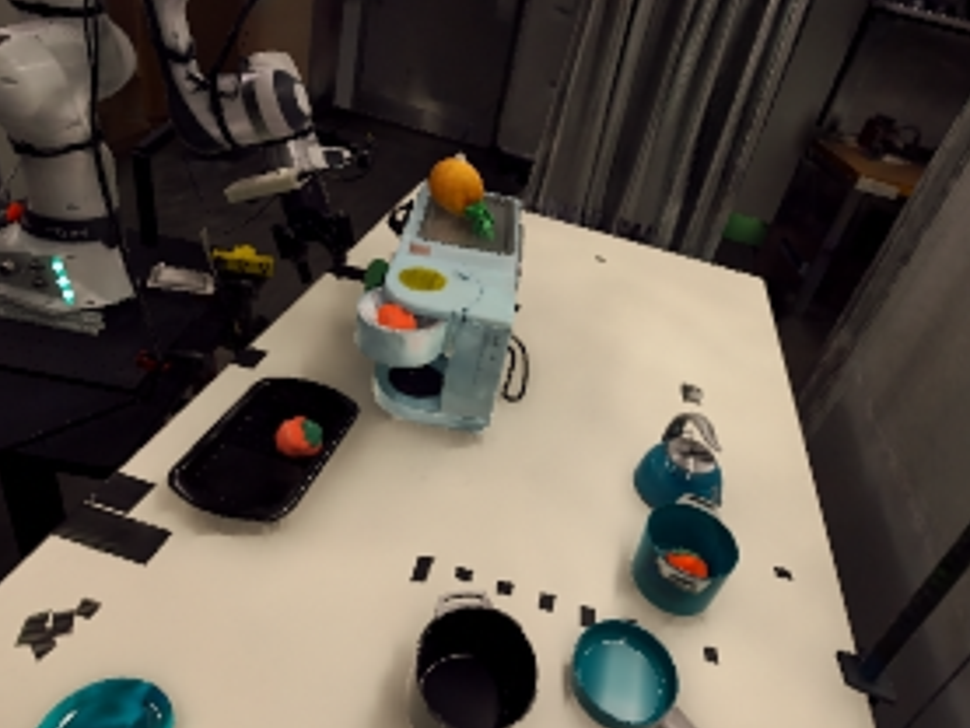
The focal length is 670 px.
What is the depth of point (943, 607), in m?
1.102
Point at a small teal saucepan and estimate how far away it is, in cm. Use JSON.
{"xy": [621, 673], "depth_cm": 71.9}
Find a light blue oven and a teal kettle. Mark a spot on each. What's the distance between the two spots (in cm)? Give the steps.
Light blue oven: pixel (442, 281), depth ≈ 91.8 cm
Teal kettle: pixel (667, 474), depth ≈ 91.9 cm
Difference in the image plane ≈ 40.3 cm
Depth difference = 91.9 − 91.8 = 0.1 cm
Distance = √(difference in the image plane² + depth difference²) = √(40.3² + 0.1²) = 40.3 cm
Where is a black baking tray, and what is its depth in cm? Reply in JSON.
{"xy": [239, 474], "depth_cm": 83.1}
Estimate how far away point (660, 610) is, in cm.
80.0
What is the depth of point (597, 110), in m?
2.649
